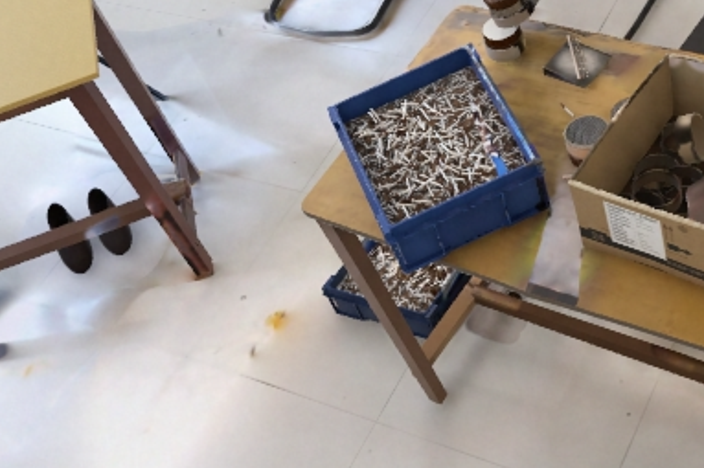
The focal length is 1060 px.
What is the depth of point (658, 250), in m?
1.71
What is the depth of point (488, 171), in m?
1.86
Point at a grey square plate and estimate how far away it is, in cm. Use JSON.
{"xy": [598, 61], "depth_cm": 209.2}
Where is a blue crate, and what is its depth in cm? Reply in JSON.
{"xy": [423, 237], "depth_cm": 182.4}
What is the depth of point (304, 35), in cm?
360.9
